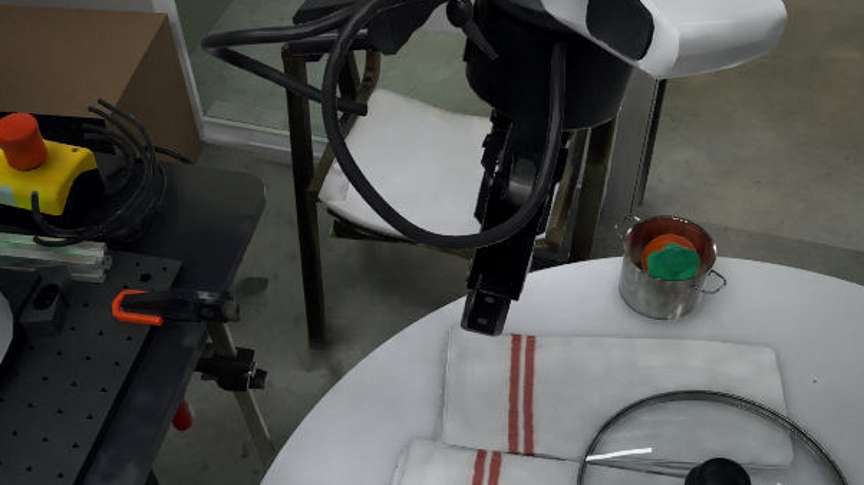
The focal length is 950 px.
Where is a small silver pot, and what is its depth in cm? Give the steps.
Pixel: (679, 296)
Opposite edges: (667, 215), (674, 319)
Apparent size = sqrt((674 - 667)^2 + (319 - 215)^2) = 104 px
Actual size ≈ 11.2 cm
Distance from the camera = focal length * actual size / apparent size = 950 * 11.2 / 104 = 102.3 cm
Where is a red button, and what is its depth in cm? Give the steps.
Pixel: (22, 138)
Opposite edges: (8, 114), (34, 167)
Apparent size = sqrt((34 - 8)^2 + (167 - 114)^2) = 59 px
Actual size ≈ 5.0 cm
Distance from the camera = focal length * actual size / apparent size = 950 * 5.0 / 59 = 80.5 cm
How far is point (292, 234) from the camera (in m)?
2.108
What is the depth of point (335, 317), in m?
1.946
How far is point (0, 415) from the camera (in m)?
0.727
